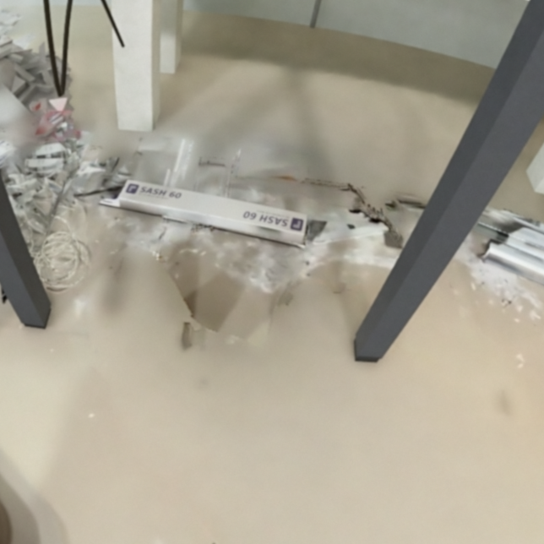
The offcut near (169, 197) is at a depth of 0.891 m.
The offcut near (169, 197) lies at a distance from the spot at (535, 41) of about 0.698 m.
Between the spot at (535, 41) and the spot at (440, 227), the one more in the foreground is the spot at (535, 41).
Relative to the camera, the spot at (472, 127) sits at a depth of 0.430 m.
